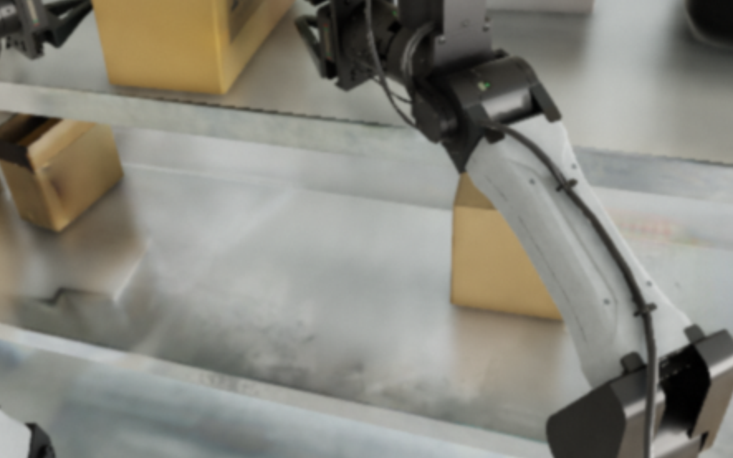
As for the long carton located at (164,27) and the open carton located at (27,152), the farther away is the open carton.
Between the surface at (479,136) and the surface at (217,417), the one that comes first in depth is the surface at (479,136).
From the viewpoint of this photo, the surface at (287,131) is 75 centimeters away.
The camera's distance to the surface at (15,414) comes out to 149 centimeters.
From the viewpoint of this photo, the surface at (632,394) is 49 centimeters away.
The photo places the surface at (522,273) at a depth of 104 centimeters.
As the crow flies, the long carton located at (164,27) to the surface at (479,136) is 34 centimeters.
